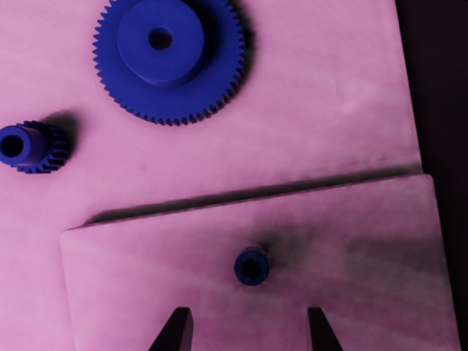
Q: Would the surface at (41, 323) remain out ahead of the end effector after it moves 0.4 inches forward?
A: Yes.
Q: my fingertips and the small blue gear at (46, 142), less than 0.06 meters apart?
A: No.
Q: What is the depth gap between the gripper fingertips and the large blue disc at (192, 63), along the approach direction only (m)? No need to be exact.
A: 0.07
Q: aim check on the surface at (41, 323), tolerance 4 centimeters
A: No.
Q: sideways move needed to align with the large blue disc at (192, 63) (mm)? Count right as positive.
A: -23
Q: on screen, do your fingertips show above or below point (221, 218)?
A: Below.
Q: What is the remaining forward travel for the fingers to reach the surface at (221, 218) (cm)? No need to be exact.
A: 4
